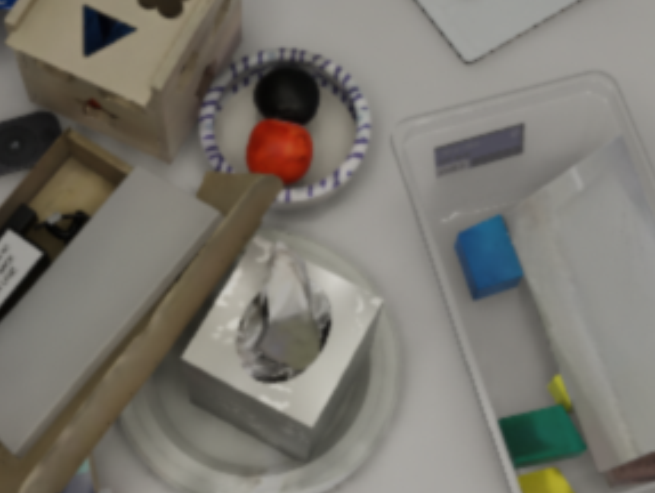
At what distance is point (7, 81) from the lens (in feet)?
4.067

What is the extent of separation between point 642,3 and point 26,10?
570 millimetres

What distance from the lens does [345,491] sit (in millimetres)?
1121

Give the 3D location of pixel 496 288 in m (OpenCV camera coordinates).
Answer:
(0.142, 0.035, 1.166)

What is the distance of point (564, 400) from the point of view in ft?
3.692

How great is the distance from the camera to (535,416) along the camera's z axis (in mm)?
1117

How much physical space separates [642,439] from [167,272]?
0.386 meters

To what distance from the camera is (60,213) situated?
1194 mm

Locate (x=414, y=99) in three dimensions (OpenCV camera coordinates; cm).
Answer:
(7.8, -13.3, 124.8)

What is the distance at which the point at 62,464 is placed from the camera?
3.177 feet

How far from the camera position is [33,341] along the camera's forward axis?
3.588ft

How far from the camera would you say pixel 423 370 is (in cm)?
115.8

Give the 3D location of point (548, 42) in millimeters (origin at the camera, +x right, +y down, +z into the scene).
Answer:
(205, -189, 1274)

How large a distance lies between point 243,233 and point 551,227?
0.268m

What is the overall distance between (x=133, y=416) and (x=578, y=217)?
39.1cm

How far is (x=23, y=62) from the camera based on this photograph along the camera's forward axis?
115.8cm
